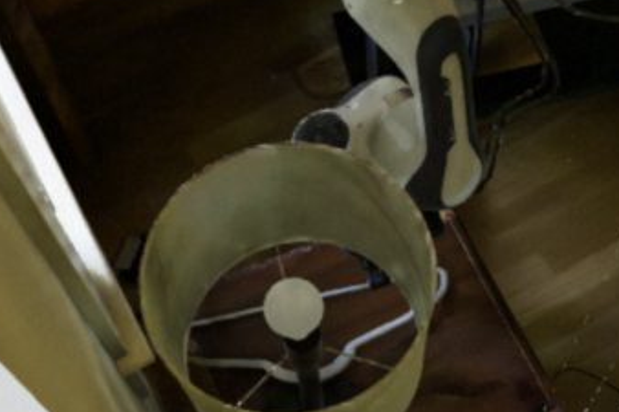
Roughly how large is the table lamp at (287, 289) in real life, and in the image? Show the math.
Physical span ≈ 31.5 cm
Edge pixels: (183, 185), (406, 408)
Span in the image = √((406 - 183)² + (408 - 185)²) = 315 px
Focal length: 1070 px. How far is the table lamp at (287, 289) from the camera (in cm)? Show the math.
Distance from the camera = focal length × physical span / span in the image = 1070 × 31.5 / 315 = 107.0 cm
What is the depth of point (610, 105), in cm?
220.9
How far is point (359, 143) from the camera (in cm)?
118.6
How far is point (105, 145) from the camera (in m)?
2.229
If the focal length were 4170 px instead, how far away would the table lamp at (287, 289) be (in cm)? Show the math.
Distance from the camera = focal length × physical span / span in the image = 4170 × 31.5 / 315 = 417.0 cm
